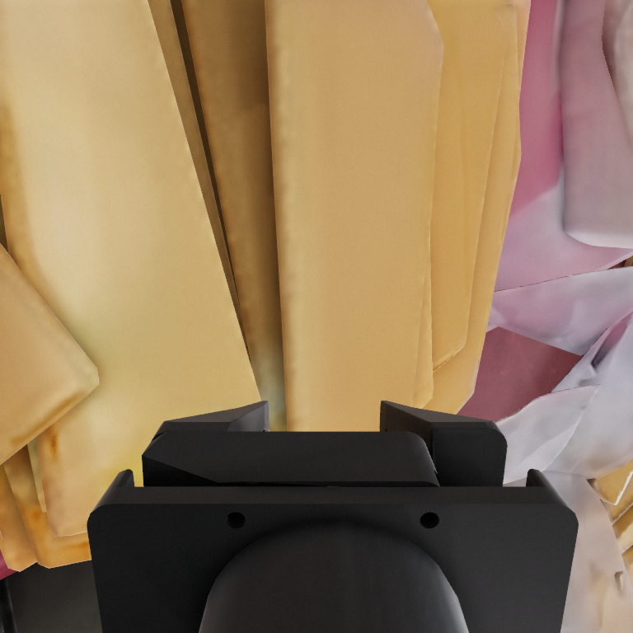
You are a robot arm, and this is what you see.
| the spot at pixel x=274, y=23 camera depth | 24cm |
| lens-to-spot at pixel x=169, y=293 distance | 26cm |
| the spot at pixel x=153, y=624 or the spot at pixel x=311, y=11 in front | the spot at pixel x=153, y=624 |
